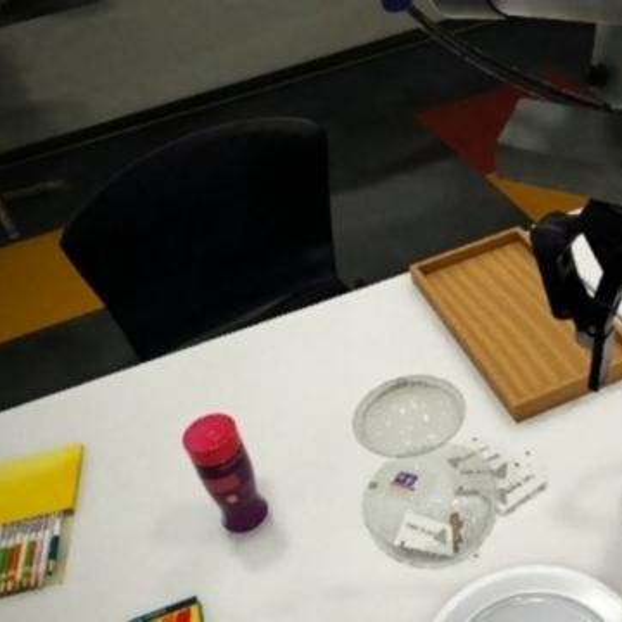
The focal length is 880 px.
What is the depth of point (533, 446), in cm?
89.6
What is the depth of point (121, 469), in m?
0.968
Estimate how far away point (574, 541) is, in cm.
79.6
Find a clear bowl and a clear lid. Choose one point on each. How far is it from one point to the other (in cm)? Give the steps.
Clear bowl: at (446, 491), depth ≈ 85.1 cm
Clear lid: at (420, 399), depth ≈ 92.6 cm
Offset across the image ≈ 8.5 cm
Depth offset = 92.6 − 85.1 = 7.5 cm
Total distance = √(offset across the image² + depth offset²) = √(8.5² + 7.5²) = 11.3 cm
